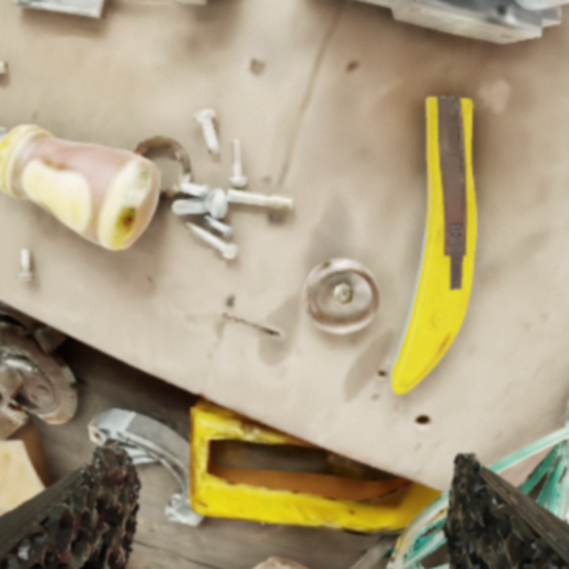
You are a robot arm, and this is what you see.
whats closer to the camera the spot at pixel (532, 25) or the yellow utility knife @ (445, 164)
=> the spot at pixel (532, 25)
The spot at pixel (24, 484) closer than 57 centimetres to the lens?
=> yes
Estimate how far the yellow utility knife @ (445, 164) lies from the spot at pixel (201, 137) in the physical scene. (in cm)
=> approx. 8.2 centimetres
